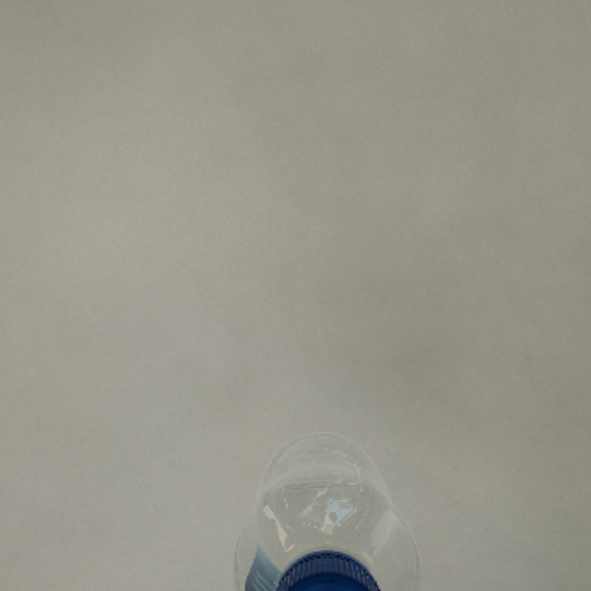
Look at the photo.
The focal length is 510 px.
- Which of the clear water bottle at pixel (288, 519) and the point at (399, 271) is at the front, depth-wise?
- the clear water bottle at pixel (288, 519)
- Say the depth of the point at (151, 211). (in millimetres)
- 296 millimetres
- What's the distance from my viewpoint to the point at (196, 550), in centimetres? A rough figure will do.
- 27 centimetres
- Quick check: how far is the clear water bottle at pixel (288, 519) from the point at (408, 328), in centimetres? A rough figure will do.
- 15 centimetres
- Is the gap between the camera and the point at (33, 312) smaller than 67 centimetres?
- yes
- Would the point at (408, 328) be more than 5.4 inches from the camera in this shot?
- yes
